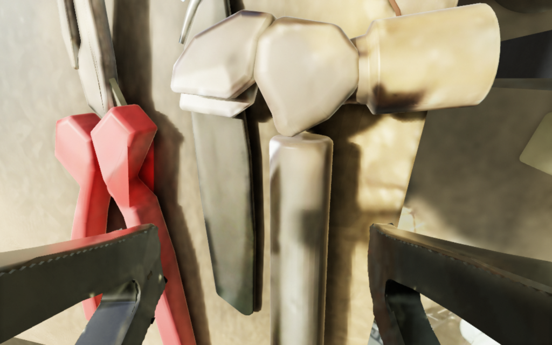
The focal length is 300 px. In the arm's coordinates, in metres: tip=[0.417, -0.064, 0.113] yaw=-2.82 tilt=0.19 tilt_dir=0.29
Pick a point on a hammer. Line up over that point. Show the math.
Hammer: pixel (423, 45)
Spot straight below the gripper: (288, 192)
Gap right in the image ~ 0.038 m
Gap up in the image ~ 0.048 m
Image right, in the arm's axes = (cos(yaw), sin(yaw)) = (cos(-2.82), sin(-2.82)) = (-0.949, -0.316)
Image up, in the arm's axes = (-sin(yaw), cos(yaw)) = (0.316, -0.949)
Move = gap right * image right + gap up * image up = 0.038 * (-0.949, -0.316) + 0.048 * (0.316, -0.949) = (-0.021, -0.058) m
Target = tip + move = (0.417, -0.064) + (-0.021, -0.058) = (0.396, -0.122) m
Distance to move = sqrt((-0.021)**2 + (-0.058)**2) = 0.062 m
Lined up before moving (within 0.02 m)? 0.062 >= 0.02, so no
